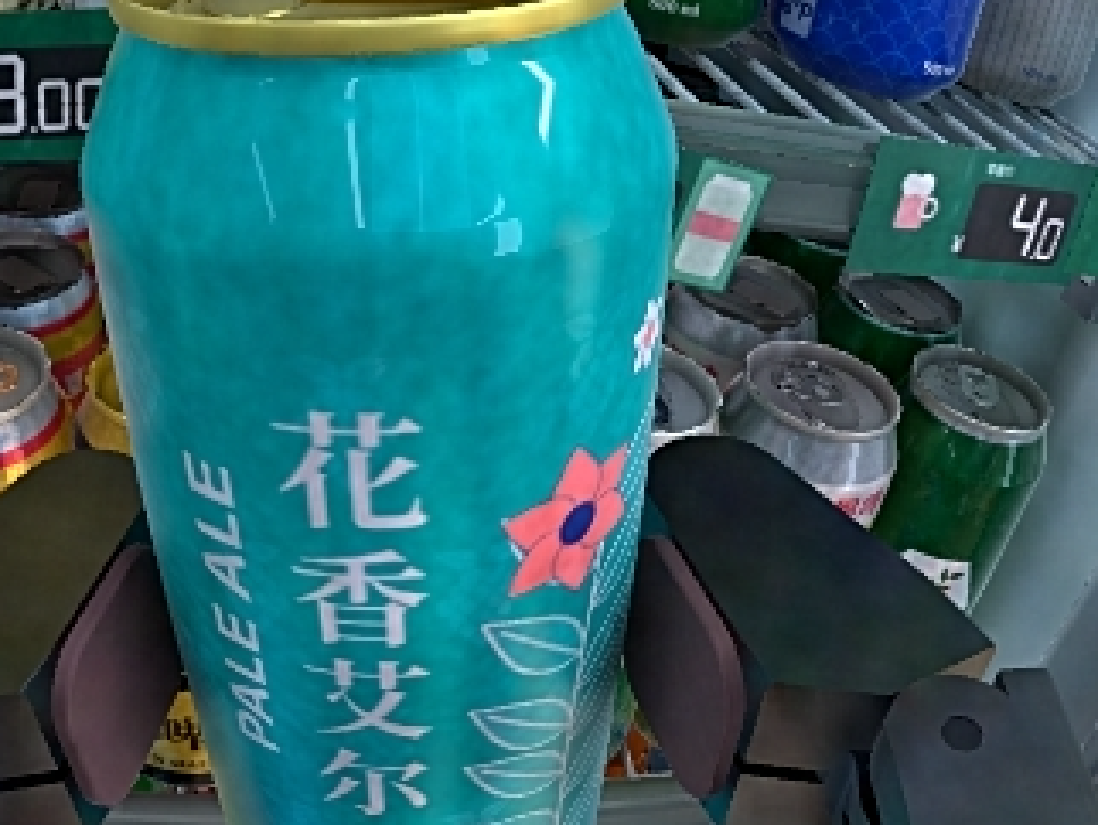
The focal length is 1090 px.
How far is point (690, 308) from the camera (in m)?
0.388
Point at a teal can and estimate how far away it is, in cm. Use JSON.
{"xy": [373, 438], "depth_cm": 9.9}
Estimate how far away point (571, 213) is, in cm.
9.5
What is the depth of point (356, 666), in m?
0.116
